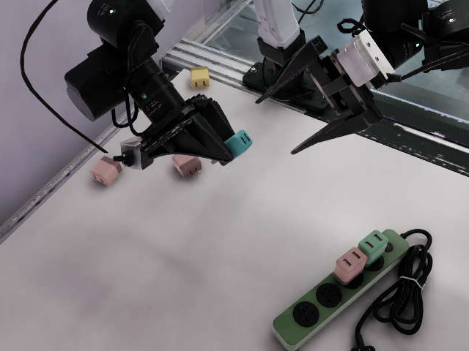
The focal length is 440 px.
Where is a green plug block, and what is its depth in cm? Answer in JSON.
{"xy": [373, 246], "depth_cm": 63.5}
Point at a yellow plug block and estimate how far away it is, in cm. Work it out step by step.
Pixel: (201, 74)
Edge pixels: (198, 66), (200, 87)
Size in the image = √((200 − 198)² + (87 − 66)²) = 21 px
Real size ≈ 5.0 cm
Distance from the camera = focal length × real size ÷ size in the image = 440 × 5.0 ÷ 21 = 104.8 cm
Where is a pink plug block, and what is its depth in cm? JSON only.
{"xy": [357, 258], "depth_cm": 62.6}
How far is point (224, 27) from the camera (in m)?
1.122
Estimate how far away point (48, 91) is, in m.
0.824
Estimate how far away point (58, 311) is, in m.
0.691
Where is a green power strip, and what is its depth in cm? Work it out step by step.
Pixel: (330, 290)
Edge pixels: (330, 274), (353, 301)
Size in the image = √((353 − 330)² + (301 − 274)²) = 35 px
Real size ≈ 5.1 cm
Distance from the camera = focal length × real size ÷ size in the image = 440 × 5.1 ÷ 35 = 64.1 cm
